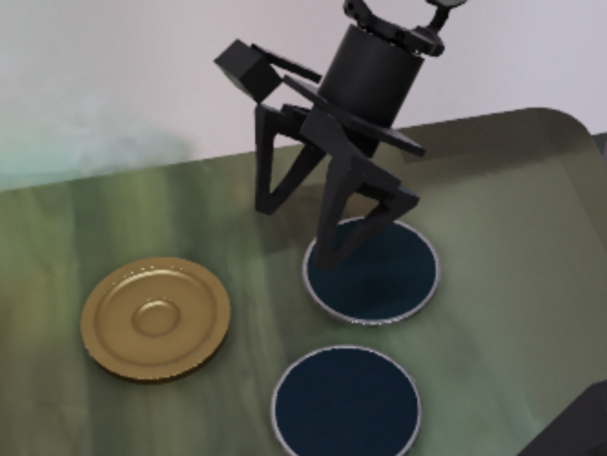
Operator: How distant is the dark blue coaster at 370,404 from the round gold lid at 155,332?
Robot: 169 millimetres
Operator: Compute the depth of the round gold lid at 155,332 in camera coordinates.
Robot: 837 millimetres
Operator: If I'm looking through this camera, how far away is the dark blue coaster at 370,404?
Robot: 790 millimetres
Operator: Estimate how far the spot at 41,290 lies from the spot at 363,356 in the physical scene.
Robot: 255 millimetres
